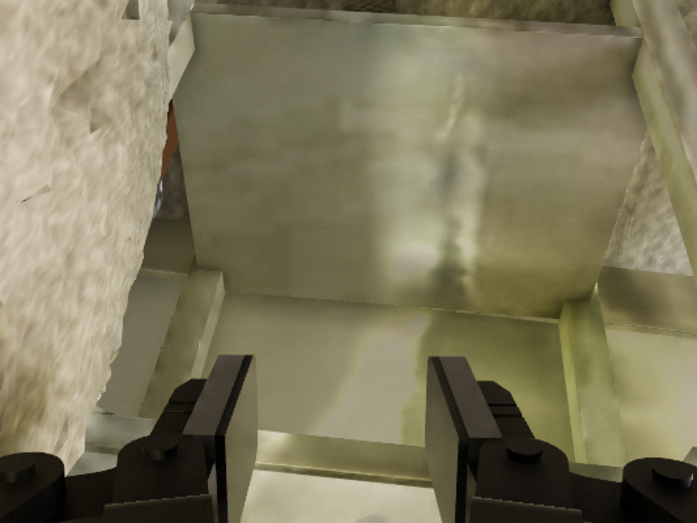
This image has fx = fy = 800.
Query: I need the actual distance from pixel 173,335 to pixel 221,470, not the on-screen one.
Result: About 539 millimetres apart.
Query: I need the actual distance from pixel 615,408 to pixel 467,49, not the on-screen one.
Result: About 287 millimetres apart.
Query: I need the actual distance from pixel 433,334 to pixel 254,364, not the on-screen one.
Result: About 585 millimetres apart.
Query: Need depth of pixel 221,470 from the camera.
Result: 121 millimetres from the camera.
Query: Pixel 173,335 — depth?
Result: 645 millimetres.
